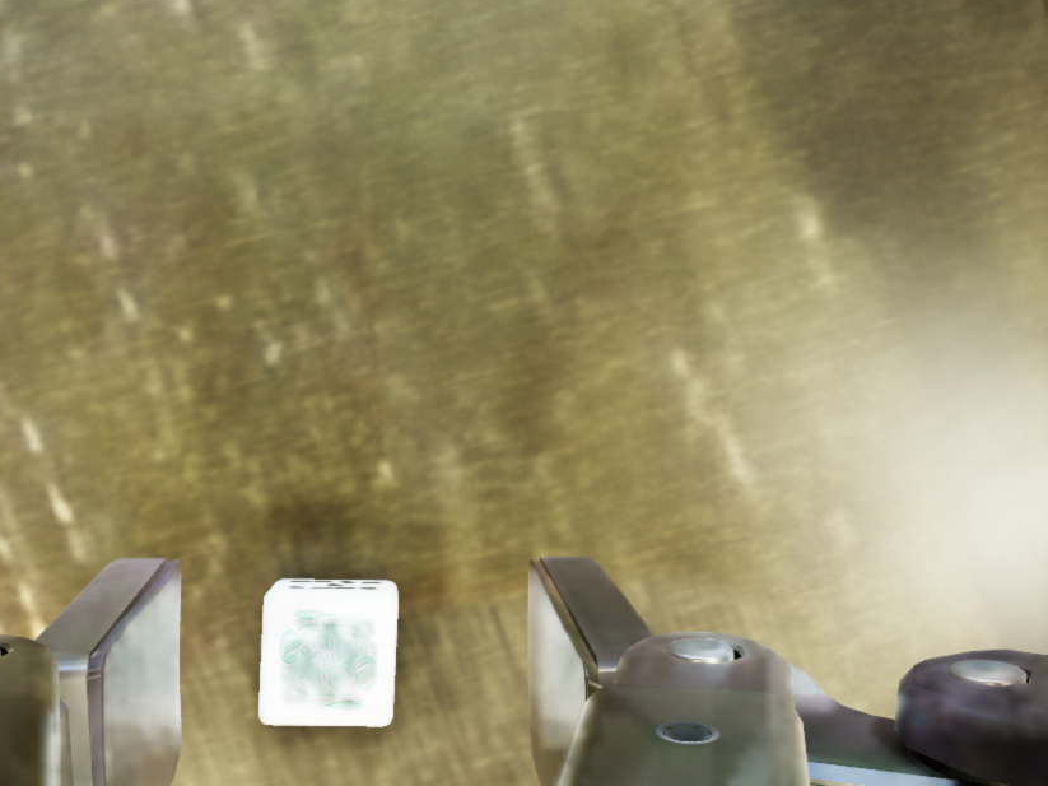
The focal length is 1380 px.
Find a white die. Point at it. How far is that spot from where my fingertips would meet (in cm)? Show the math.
Where the fingertips would meet: pixel (356, 649), depth ≈ 14.6 cm
White die: pixel (311, 673), depth ≈ 16.2 cm
Forward = object depth − fingertip depth = 16.2 − 14.6 = 1.6 cm
Right of the fingertips ≈ -0.6 cm
Down from the fingertips ≈ 0.6 cm
Straight-line distance = √(forward² + right² + down²) = √(1.6² + (-0.6)² + 0.6²) = 1.8 cm
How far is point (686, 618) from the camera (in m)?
0.179
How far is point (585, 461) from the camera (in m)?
0.179
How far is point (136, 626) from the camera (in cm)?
12.1
